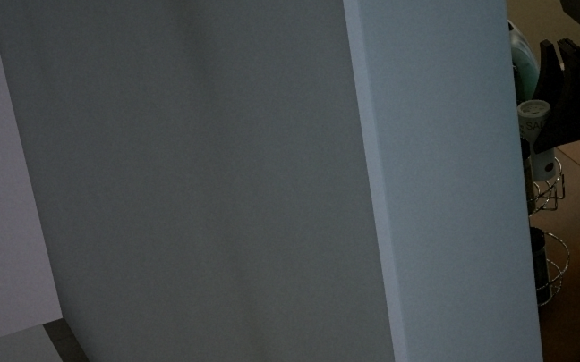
Query: More than 5.6 m between the camera and the wire spice rack at (555,189)? Answer yes or no.
Result: No
Query: I need the depth offset of point (197,283) relative to point (314,263), please. Answer in m. Answer in a sentence.
Result: How much farther point (197,283) is than point (314,263) from the camera: 0.65 m.
Query: Is it more than 6 m from the camera to point (204,106)? Answer yes or no.
Result: No
Query: What's the depth to point (263,156), in m? Answer in a sentence.
Result: Point (263,156) appears at a camera distance of 2.20 m.
